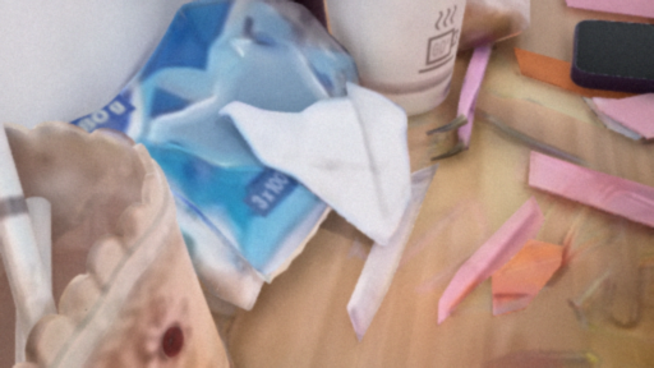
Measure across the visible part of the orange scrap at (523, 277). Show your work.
Real size ≈ 1.7 cm
Endpoints: (508, 262), (538, 292)
Apparent size = √((538 - 508)² + (292 - 262)²) = 42 px
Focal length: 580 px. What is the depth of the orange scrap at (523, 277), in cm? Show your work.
Depth = focal length × real size / apparent size = 580 × 1.7 / 42 = 23.5 cm
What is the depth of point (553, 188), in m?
0.260
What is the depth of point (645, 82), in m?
0.305
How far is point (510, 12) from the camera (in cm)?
34.2
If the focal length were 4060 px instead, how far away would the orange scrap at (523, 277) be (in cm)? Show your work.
Depth = focal length × real size / apparent size = 4060 × 1.7 / 42 = 164.3 cm
